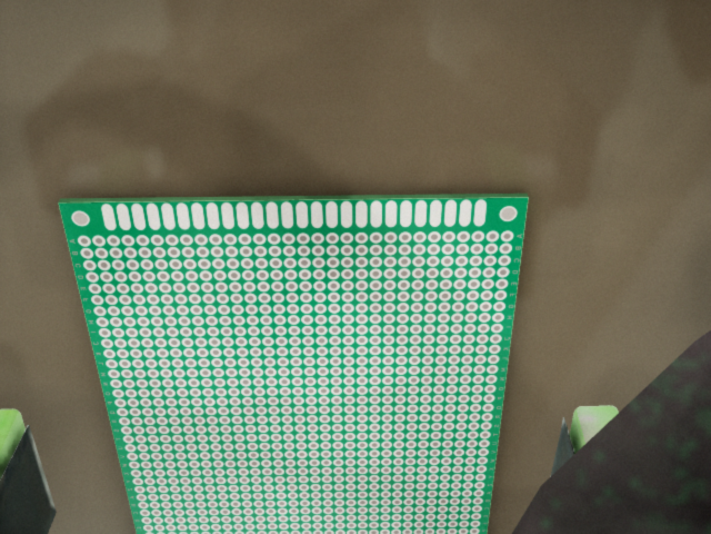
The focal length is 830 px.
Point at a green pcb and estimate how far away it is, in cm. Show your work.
Location: (200, 325)
Opposite edges: (96, 363), (507, 363)
Size in the image = 507 − 96 = 411 px
Actual size ≈ 8.0 cm
Depth = focal length × actual size / size in the image = 830 × 8.0 / 411 = 16.2 cm
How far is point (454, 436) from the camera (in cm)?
17.3
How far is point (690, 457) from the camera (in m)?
0.022
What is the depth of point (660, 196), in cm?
14.4
